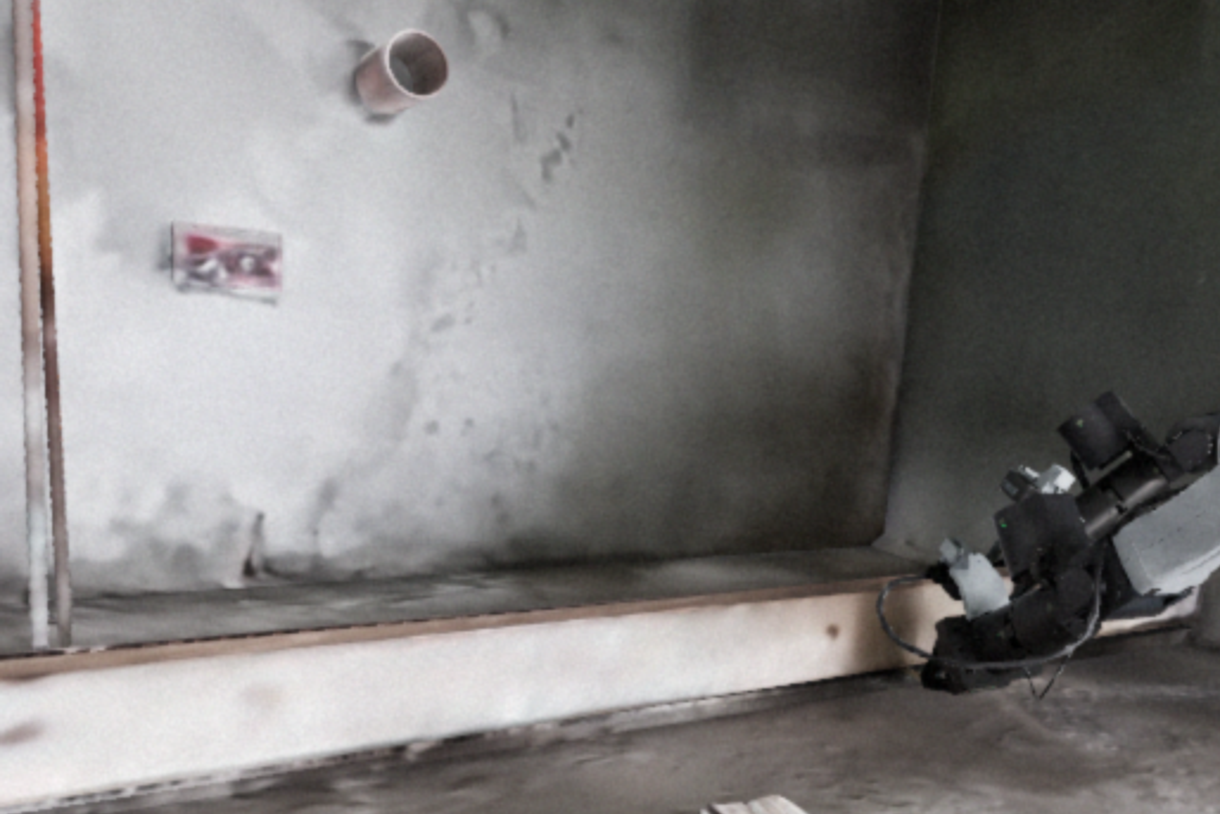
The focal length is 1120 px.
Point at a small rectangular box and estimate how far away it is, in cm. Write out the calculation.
Position in the image: (224, 262)
Edge pixels: (224, 286), (229, 225)
Size in pixels = √((229 - 224)² + (286 - 225)²) = 61 px
Physical size ≈ 6.4 cm
Distance from the camera = focal length × physical size / size in pixels = 1120 × 6.4 / 61 = 117.5 cm
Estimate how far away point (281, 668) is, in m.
0.754
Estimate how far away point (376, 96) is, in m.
1.216
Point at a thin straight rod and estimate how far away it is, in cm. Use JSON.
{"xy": [27, 77], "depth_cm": 65.3}
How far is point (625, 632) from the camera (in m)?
0.906
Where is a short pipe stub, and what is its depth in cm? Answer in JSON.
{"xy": [409, 51], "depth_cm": 122.5}
